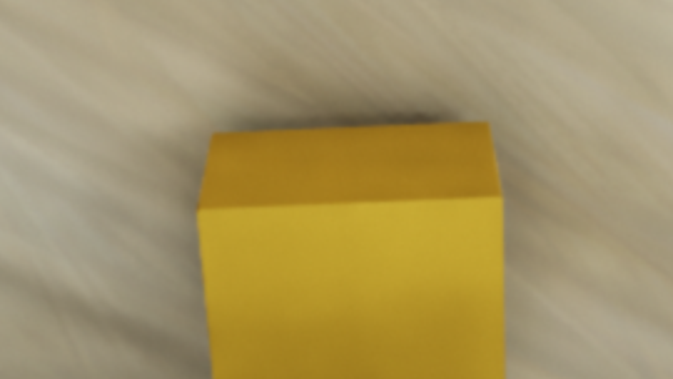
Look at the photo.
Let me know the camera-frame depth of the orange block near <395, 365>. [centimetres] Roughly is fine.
18 cm
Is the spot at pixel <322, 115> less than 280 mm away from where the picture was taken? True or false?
true
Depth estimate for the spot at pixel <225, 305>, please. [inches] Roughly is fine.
7 in
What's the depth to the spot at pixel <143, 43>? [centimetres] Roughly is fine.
19 cm
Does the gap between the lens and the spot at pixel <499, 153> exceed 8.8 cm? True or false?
true
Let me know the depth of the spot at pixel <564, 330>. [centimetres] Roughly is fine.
20 cm
